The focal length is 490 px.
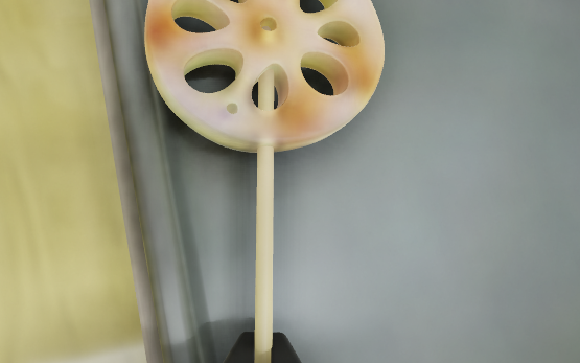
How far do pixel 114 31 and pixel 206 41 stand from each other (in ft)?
0.085

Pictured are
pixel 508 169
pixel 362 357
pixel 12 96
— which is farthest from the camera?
pixel 12 96

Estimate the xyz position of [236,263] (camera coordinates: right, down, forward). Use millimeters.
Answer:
(-14, 21, 124)

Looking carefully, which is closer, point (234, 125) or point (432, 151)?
point (234, 125)

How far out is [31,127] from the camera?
0.177 m

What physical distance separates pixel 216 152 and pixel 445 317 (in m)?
0.079

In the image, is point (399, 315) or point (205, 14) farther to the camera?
point (399, 315)

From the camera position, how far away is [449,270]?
142 millimetres

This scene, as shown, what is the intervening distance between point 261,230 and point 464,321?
73mm

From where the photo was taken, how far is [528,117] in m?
0.161

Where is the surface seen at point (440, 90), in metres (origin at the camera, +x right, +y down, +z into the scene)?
(0.046, -0.028, 0.153)

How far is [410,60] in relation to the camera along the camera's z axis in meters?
0.152

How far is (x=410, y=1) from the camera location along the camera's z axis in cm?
15.6

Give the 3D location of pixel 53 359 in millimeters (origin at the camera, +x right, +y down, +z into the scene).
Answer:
(-82, 61, 165)

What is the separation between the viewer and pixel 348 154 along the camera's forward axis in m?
0.140

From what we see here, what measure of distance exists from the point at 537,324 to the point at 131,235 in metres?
0.121

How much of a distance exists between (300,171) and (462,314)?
0.205 ft

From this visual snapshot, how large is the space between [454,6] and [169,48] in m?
0.100

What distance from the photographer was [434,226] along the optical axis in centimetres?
14.3

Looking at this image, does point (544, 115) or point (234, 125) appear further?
point (544, 115)

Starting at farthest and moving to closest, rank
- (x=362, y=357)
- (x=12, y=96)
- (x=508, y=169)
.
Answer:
(x=12, y=96) > (x=508, y=169) > (x=362, y=357)

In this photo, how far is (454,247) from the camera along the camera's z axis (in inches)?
5.67

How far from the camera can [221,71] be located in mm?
133
